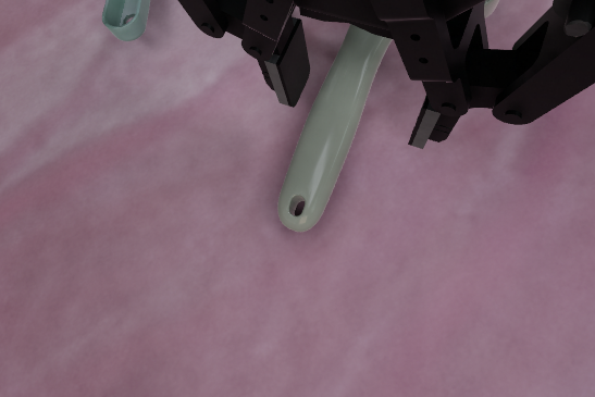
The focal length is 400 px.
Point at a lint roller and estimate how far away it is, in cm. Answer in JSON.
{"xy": [317, 187], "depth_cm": 20.3}
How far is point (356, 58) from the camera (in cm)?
19.9
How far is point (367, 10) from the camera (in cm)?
10.7
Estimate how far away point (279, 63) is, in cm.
15.4
